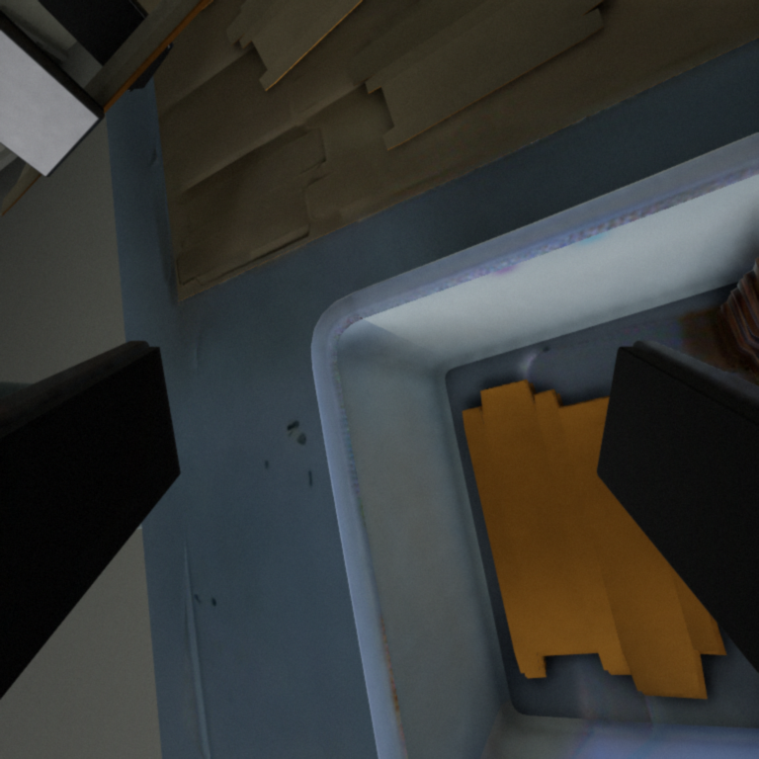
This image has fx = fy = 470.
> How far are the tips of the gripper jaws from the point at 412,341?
0.127 m
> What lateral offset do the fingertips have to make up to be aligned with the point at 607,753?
Right 0.094 m
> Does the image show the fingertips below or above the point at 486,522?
Above
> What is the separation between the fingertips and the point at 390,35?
0.291 m
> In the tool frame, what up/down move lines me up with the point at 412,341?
Down 0.018 m
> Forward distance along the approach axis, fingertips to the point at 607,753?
0.047 m
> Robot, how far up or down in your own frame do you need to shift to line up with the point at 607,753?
Down 0.177 m
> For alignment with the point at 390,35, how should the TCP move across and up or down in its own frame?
Right 0.001 m and up 0.143 m
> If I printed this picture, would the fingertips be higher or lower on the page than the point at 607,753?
Higher
